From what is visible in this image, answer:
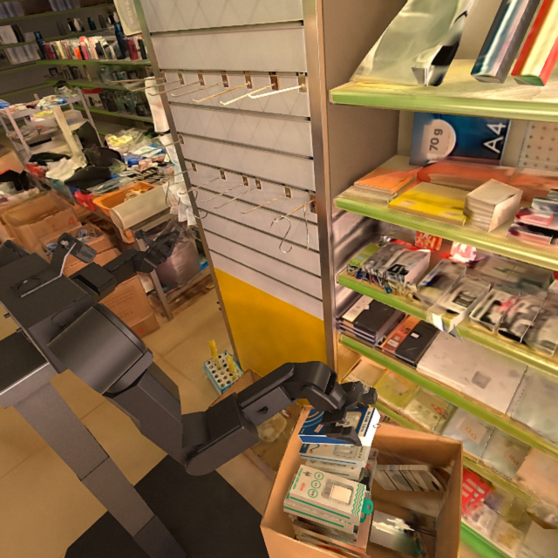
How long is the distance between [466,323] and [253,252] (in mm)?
788

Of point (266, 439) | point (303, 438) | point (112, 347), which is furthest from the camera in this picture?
point (266, 439)

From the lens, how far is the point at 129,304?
8.072 feet

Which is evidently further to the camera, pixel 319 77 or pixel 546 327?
pixel 546 327

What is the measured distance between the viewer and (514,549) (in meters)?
1.32

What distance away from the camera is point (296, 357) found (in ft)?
5.52

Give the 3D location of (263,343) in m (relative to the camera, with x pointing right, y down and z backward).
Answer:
(-0.073, 0.313, -1.840)

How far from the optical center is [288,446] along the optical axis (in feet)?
3.18

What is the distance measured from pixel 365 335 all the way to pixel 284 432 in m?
0.88

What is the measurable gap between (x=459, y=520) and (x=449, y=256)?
768 mm

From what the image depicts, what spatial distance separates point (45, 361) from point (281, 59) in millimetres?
855

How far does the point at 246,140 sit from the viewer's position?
1176mm

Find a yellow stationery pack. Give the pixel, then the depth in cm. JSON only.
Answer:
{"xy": [433, 195], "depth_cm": 99.0}

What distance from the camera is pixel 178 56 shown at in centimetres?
118.4

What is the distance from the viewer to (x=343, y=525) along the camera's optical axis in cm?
91.4

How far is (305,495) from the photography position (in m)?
0.94

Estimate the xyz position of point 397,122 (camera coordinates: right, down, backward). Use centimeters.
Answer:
(37.6, -49.8, -121.8)

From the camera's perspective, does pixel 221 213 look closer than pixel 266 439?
Yes
